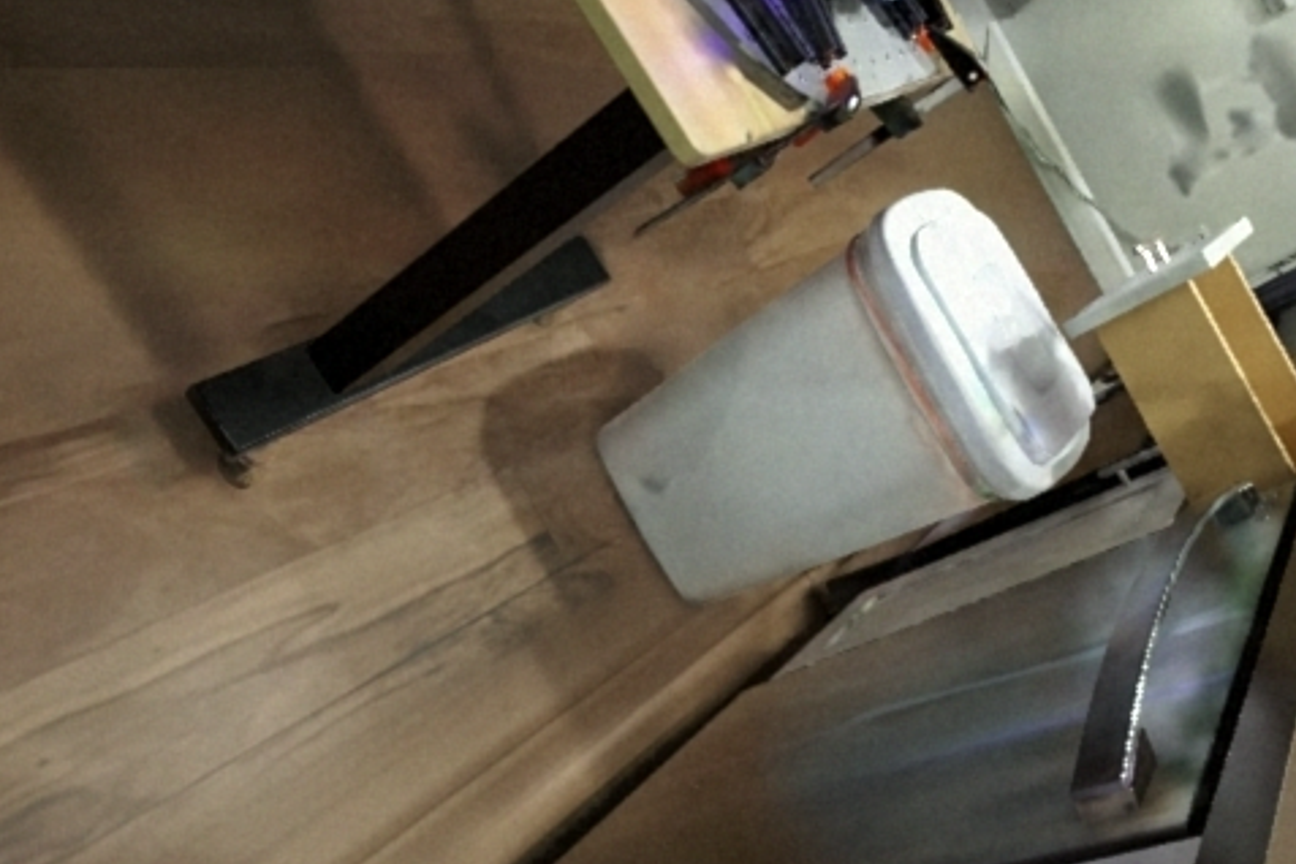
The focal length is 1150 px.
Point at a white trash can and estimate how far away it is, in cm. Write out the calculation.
Location: (743, 476)
Edge pixels: (645, 540), (1043, 301)
Apparent size = √((1043 − 645)² + (540 − 301)²) = 464 px
Actual size ≈ 63.6 cm
Distance from the camera = focal length × actual size / apparent size = 1150 × 63.6 / 464 = 157.6 cm
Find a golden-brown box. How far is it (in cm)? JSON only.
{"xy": [1204, 389], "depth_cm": 119.8}
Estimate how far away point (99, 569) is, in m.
1.07
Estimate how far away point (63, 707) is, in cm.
100.4
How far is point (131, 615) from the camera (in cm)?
107.8
